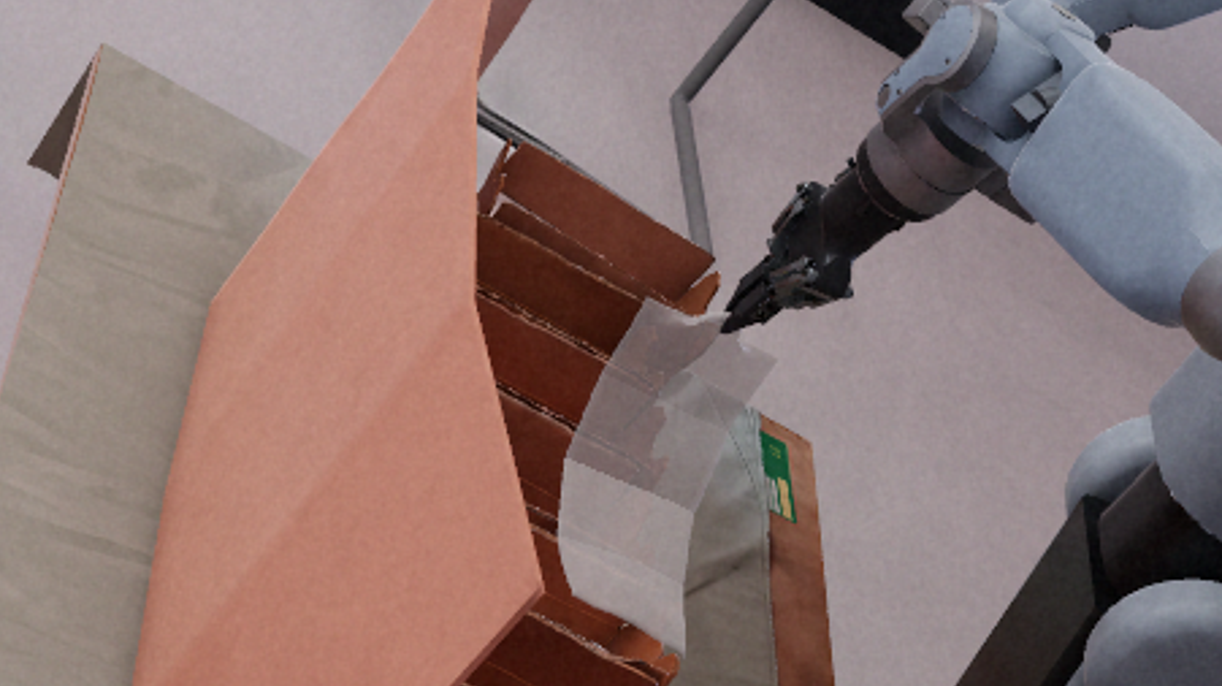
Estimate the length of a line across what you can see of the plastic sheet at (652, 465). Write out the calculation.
Physical size ~ 22.6 cm
Endpoints: (607, 612), (700, 314)
Size in pixels = sqrt((700 - 607)**2 + (612 - 314)**2) = 312 px
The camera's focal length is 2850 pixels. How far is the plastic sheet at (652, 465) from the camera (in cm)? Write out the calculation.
Distance = focal length * physical size / size in pixels = 2850 * 22.6 / 312 = 206.4 cm
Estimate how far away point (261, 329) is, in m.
2.137
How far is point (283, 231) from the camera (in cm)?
224.9
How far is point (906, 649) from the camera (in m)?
3.624
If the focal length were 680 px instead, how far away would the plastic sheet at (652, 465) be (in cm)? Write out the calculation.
Distance = focal length * physical size / size in pixels = 680 * 22.6 / 312 = 49.3 cm
